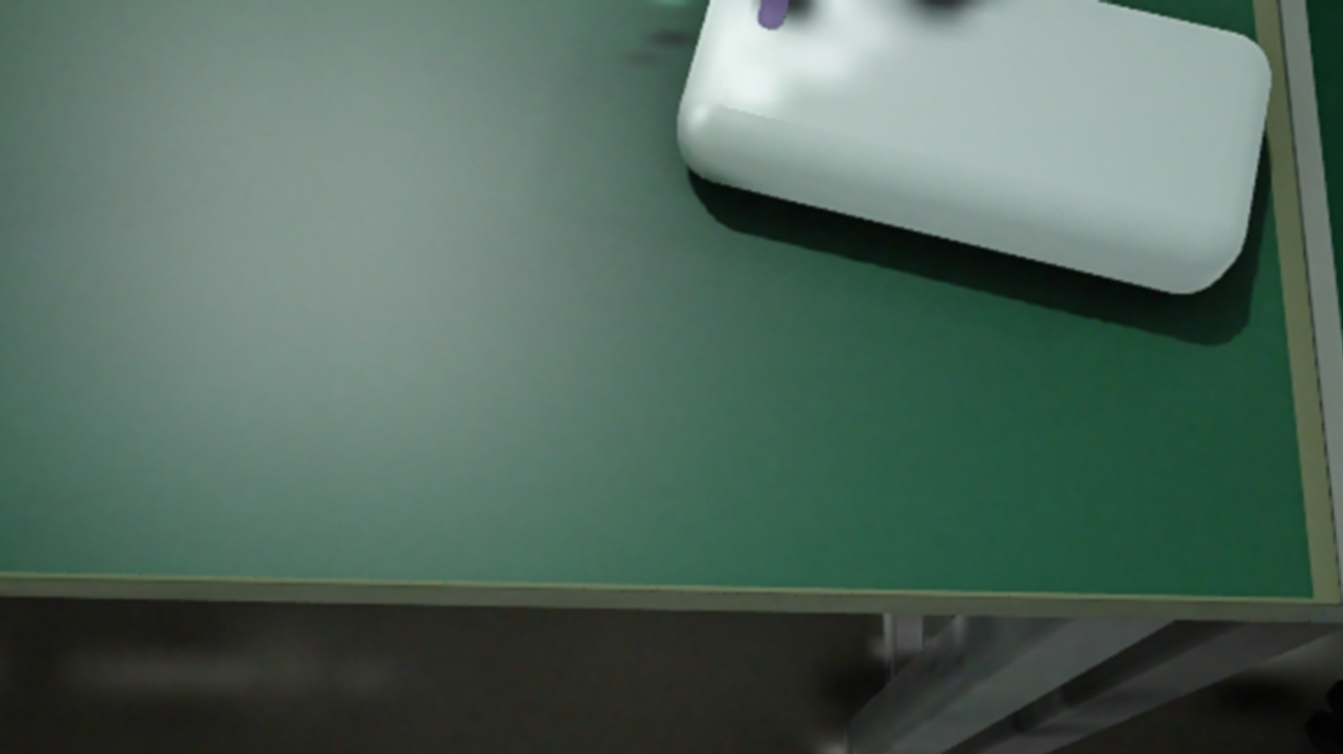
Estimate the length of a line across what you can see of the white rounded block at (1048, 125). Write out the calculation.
Actual size: about 14.9 cm
Endpoints: (698, 41), (1254, 175)
Size in the image = sqrt((1254 - 698)^2 + (175 - 41)^2) = 572 px
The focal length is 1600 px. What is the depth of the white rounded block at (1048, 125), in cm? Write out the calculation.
Depth = focal length * actual size / size in the image = 1600 * 14.9 / 572 = 41.7 cm
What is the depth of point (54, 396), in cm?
42.6
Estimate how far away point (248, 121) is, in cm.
45.1
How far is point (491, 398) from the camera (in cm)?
42.7
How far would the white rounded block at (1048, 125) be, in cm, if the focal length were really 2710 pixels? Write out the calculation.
Depth = focal length * actual size / size in the image = 2710 * 14.9 / 572 = 70.6 cm
